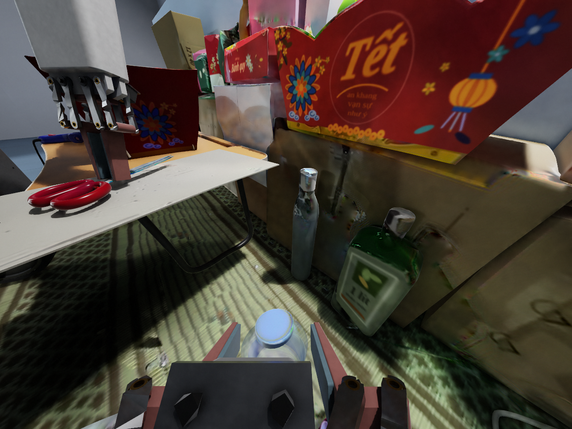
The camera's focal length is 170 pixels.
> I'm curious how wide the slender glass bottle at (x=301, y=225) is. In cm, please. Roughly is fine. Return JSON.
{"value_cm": 5}
